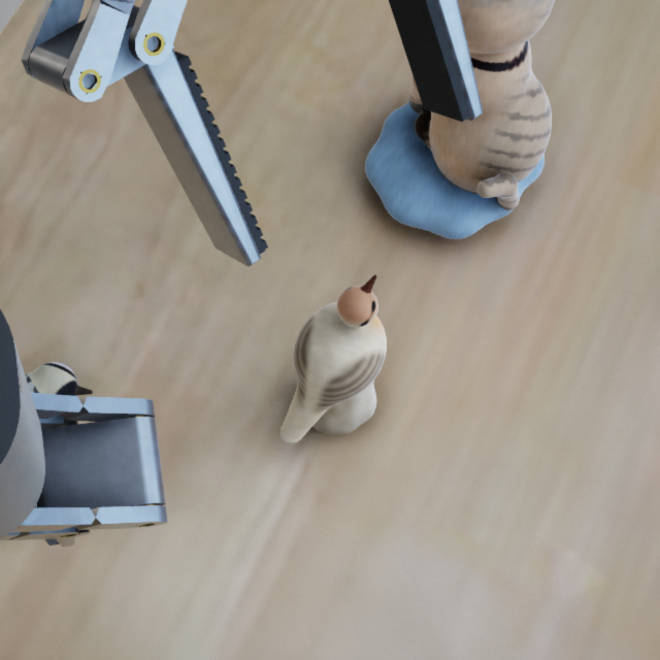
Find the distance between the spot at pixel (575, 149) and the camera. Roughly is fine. ~58 cm
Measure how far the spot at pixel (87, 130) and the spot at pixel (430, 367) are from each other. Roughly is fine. ~17 cm
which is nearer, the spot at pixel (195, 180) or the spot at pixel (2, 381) The spot at pixel (2, 381)
